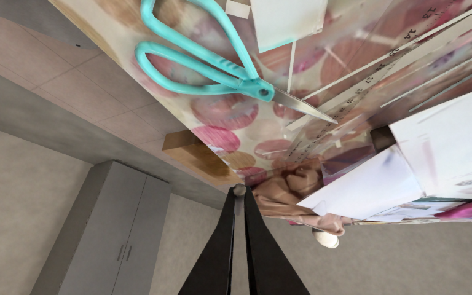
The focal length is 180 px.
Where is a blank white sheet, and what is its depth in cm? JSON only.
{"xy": [375, 192], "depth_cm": 24.7}
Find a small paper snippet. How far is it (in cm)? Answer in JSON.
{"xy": [236, 6], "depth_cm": 9.0}
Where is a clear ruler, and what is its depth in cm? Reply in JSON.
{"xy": [384, 38], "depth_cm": 10.1}
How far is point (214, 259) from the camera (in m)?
0.073
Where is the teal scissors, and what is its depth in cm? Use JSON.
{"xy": [247, 86], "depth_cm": 12.4}
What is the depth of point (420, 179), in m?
0.228
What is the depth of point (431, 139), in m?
0.143
